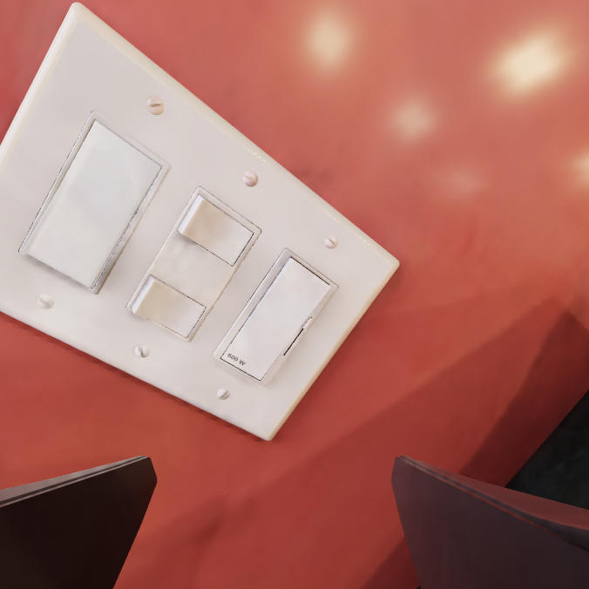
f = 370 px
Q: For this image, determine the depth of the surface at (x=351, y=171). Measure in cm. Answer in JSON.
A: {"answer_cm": 19.0}
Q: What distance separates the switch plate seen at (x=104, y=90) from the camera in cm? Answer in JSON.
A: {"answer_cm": 15.7}
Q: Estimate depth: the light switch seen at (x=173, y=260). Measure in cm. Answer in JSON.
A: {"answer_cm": 17.3}
